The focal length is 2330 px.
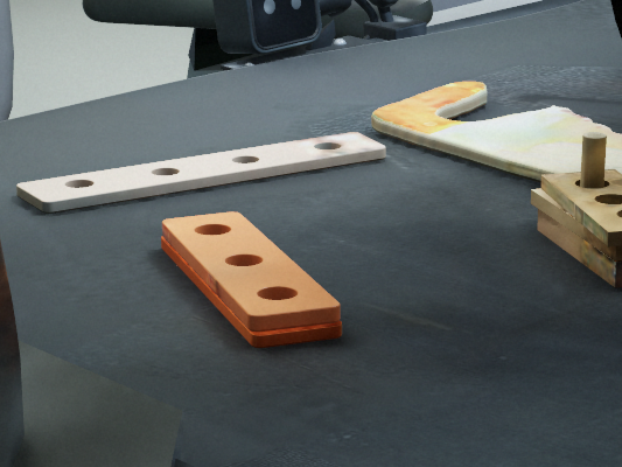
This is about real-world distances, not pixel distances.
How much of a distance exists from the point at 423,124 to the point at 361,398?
282mm

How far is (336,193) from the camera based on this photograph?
2.937 feet

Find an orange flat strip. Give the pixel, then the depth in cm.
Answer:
(326,334), 74.1 cm

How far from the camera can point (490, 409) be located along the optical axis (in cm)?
68.6

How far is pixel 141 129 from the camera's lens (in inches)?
38.86

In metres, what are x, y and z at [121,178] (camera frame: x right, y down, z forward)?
(-0.073, -0.021, 0.899)

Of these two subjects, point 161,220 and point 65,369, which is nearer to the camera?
point 65,369

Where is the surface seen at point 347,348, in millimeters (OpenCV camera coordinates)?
(11, 36, 736)

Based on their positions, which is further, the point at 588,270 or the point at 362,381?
the point at 588,270

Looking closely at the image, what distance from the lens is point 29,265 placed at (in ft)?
2.680

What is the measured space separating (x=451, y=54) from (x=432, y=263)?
0.310 m

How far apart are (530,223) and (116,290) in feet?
0.531

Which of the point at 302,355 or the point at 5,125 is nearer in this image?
the point at 302,355

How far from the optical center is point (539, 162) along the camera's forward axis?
90.5 cm

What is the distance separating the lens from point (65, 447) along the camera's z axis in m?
0.587

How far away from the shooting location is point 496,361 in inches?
28.48

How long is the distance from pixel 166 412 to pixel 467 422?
0.356ft

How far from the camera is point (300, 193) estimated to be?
89.6cm
